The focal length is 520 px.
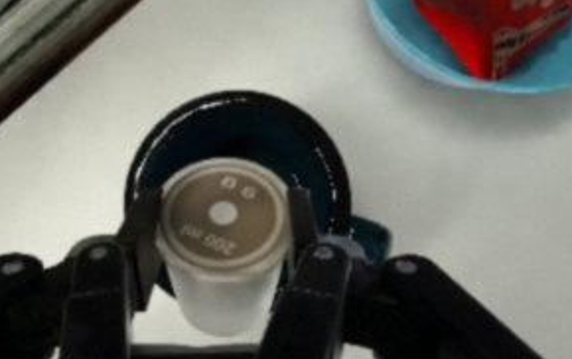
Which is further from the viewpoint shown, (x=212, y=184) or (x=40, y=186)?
(x=40, y=186)

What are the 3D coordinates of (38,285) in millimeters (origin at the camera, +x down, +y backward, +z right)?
(24, -122, -58)

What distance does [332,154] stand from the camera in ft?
0.798

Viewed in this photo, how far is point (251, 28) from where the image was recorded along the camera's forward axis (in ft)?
1.139

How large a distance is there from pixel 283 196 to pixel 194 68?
20.0cm

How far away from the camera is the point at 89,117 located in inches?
13.13

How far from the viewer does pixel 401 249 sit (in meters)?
0.331

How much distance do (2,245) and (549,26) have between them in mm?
351

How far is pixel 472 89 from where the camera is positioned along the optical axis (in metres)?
0.348

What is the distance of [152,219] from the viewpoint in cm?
15.4

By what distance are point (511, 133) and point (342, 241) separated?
24.3 cm

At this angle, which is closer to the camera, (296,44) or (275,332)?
(275,332)

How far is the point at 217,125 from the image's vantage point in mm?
265

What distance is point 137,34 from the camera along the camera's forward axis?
0.343m

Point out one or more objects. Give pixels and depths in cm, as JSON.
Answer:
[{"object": "small white cup", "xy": [221, 198], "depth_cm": 16.7}]

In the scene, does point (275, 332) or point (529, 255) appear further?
point (529, 255)

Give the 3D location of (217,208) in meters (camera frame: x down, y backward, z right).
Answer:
(0.009, -0.164, -0.022)

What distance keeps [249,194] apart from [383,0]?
0.775ft
